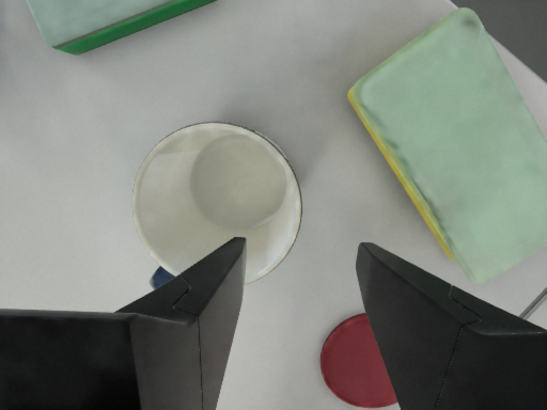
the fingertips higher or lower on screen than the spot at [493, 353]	higher
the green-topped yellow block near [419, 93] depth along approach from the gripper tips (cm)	11
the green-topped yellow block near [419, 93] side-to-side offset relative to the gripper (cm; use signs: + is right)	8
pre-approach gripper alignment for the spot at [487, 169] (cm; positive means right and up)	12, 0
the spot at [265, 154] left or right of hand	left
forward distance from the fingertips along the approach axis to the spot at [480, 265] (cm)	9
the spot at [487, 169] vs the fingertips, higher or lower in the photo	higher
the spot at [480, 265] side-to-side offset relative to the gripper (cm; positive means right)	13
